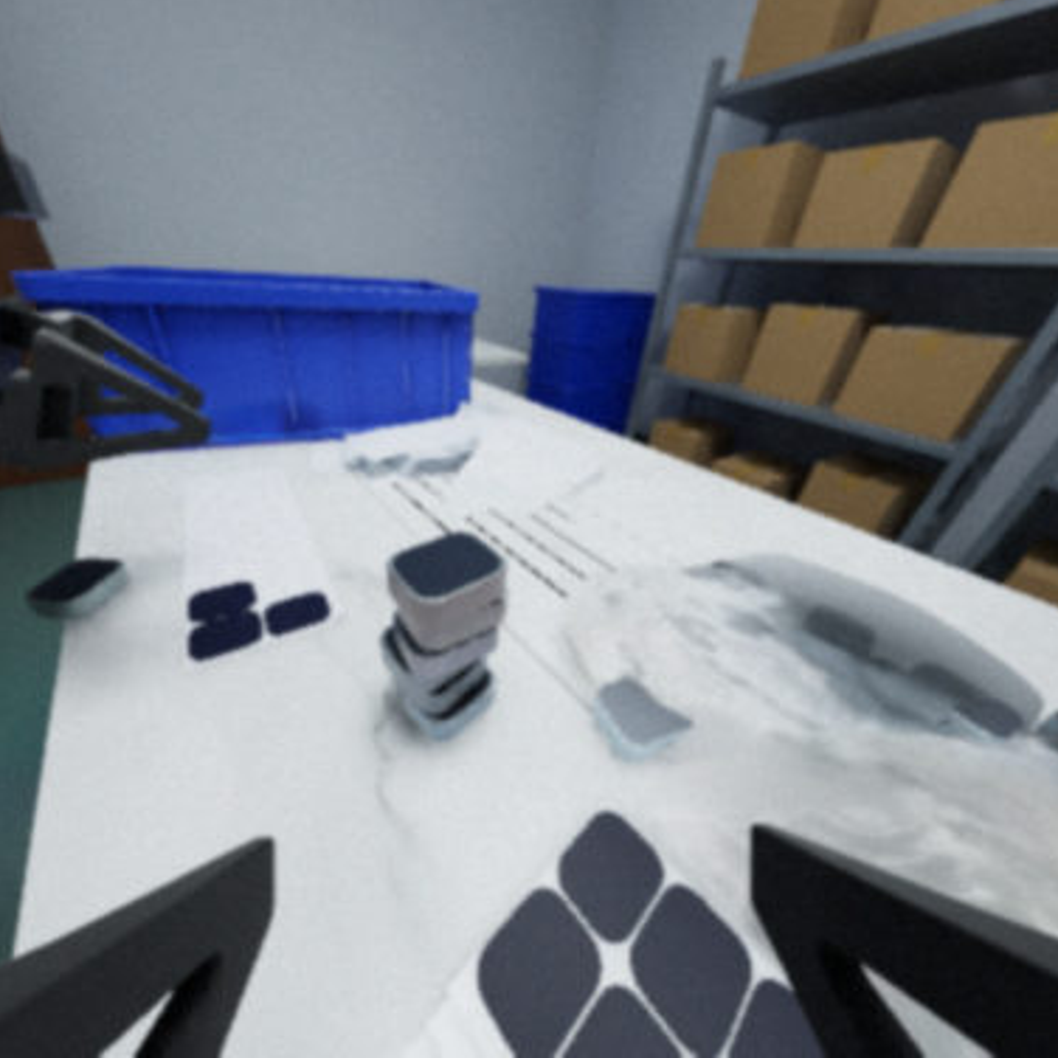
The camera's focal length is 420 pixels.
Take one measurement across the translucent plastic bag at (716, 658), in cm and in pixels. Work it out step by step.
True size ≈ 34.2 cm
Opposite edges: (568, 669), (975, 641)
Apparent size = √((975 − 568)² + (669 − 641)²) = 408 px
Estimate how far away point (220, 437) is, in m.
0.658
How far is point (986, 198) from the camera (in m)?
1.131
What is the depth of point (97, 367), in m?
0.207
